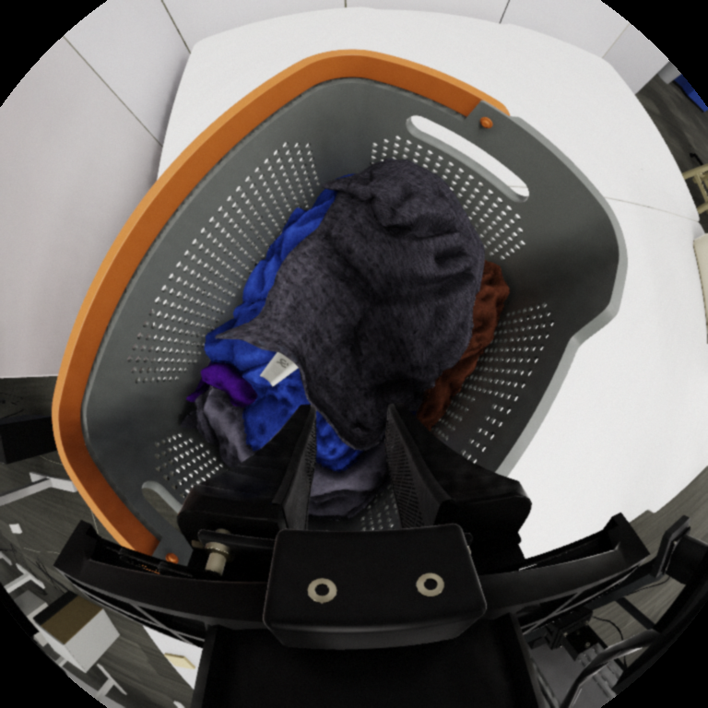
Between pixel (x=536, y=244) and the dark gray towel at (x=374, y=276), the end-of-arm tool is nearest to the dark gray towel at (x=374, y=276).
On the wrist cam picture, the gray perforated plastic basket at (x=568, y=224) is away from where the fingers aim, vertically, by 4 inches up.
The forward offset of the gray perforated plastic basket at (x=568, y=224) from the gripper's fingertips along the gripper's pointing direction is 3 inches.
To center on the purple cloth at (x=231, y=383), the arm must translate left.
